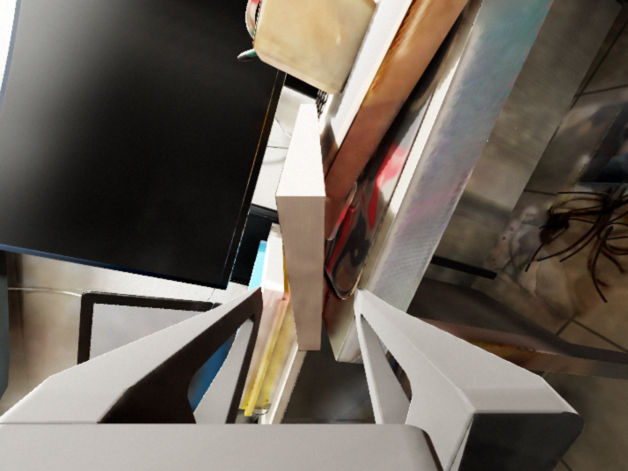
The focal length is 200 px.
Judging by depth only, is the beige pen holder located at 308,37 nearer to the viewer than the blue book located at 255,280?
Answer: Yep
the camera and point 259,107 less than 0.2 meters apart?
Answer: Nope
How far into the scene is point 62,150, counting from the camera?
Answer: 0.312 meters
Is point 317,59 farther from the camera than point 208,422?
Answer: Yep
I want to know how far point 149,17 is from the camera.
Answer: 0.308 meters
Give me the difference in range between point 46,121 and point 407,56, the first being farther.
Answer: 0.177 meters
